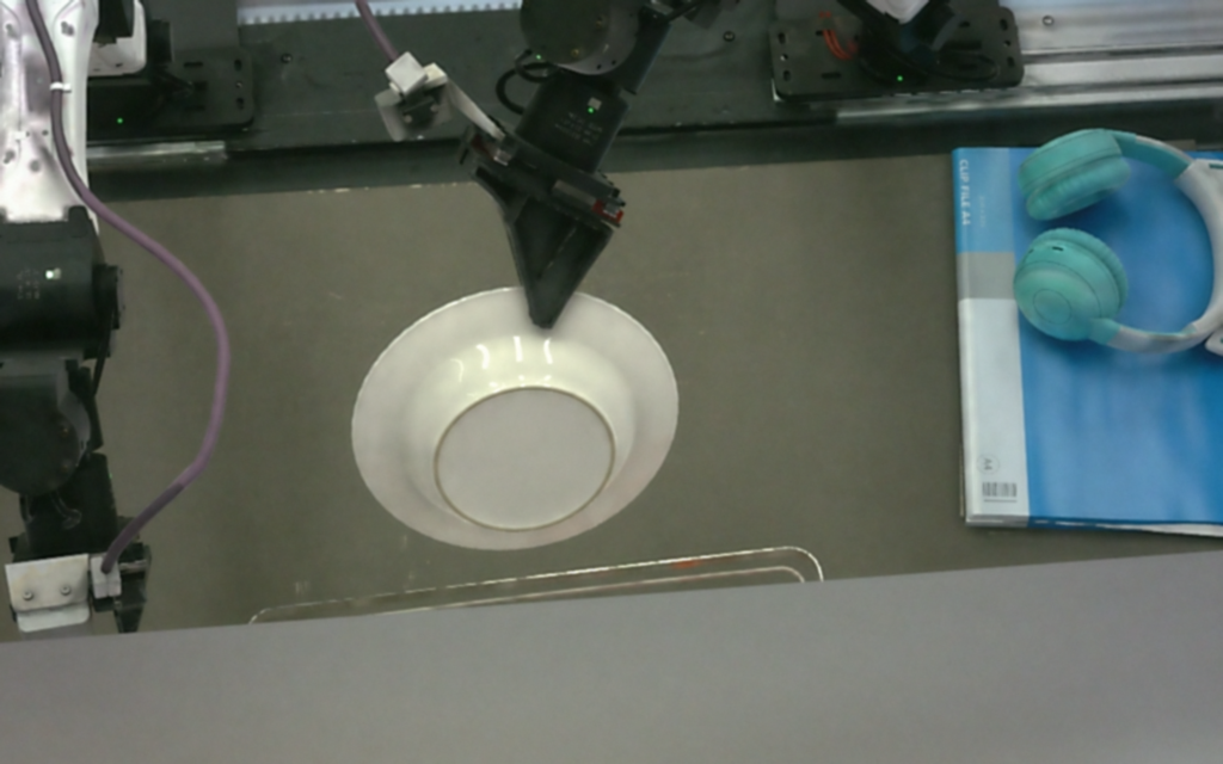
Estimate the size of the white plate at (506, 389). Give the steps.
Real span ~ 21.1 cm
Edges: (352, 418), (677, 418)
Span in the image = 677 - 352 = 325 px
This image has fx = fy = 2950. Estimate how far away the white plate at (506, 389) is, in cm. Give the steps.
Distance = focal length * real span / span in the image = 2950 * 21.1 / 325 = 191.5 cm
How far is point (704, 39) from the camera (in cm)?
236.9
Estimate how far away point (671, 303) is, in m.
2.270
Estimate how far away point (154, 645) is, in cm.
117.1
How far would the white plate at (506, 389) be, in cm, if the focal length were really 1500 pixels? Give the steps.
Distance = focal length * real span / span in the image = 1500 * 21.1 / 325 = 97.4 cm
